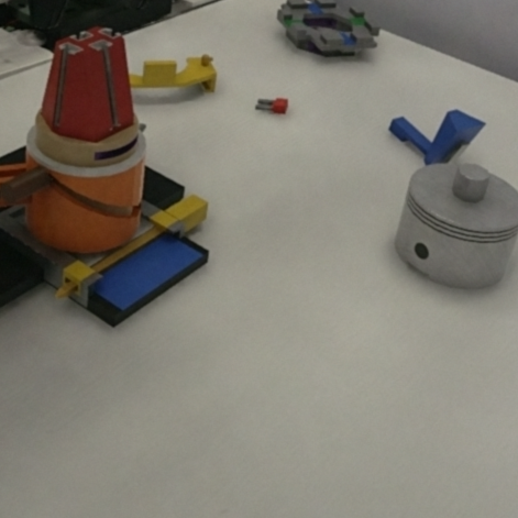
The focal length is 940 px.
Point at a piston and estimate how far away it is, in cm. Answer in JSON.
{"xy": [458, 212], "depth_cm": 67.2}
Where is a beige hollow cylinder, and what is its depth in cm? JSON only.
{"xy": [98, 152], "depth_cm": 61.1}
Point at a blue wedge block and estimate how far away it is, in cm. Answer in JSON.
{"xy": [460, 131], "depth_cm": 79.4}
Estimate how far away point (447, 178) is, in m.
0.71
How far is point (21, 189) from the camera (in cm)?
59.8
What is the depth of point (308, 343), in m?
0.62
